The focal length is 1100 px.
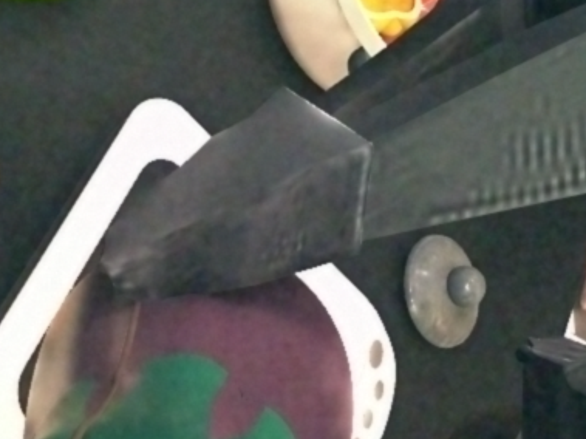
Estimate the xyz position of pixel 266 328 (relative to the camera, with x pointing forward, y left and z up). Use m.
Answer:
(0.124, 0.003, -0.012)

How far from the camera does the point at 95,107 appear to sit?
427mm

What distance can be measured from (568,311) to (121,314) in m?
0.548

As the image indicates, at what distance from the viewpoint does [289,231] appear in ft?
0.402

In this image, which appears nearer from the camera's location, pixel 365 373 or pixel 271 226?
pixel 271 226

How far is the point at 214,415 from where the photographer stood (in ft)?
0.335

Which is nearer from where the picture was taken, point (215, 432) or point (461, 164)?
point (215, 432)

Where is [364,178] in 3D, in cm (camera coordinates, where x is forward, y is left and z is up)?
(12.1, -0.8, 0.4)

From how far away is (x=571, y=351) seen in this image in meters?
0.112

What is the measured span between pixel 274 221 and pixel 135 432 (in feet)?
0.121

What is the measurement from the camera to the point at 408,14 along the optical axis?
47.3 centimetres

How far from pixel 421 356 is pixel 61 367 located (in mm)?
433

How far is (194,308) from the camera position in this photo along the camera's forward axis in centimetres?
12.2

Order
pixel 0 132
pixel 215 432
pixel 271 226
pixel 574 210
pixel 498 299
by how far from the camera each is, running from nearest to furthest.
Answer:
pixel 215 432 → pixel 271 226 → pixel 0 132 → pixel 498 299 → pixel 574 210

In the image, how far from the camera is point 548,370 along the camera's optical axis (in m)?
0.109

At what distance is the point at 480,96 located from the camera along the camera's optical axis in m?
0.119

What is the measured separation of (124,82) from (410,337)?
19.4 centimetres

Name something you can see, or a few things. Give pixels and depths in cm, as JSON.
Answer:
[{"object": "gray lid", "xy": [444, 313], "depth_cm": 53.6}]
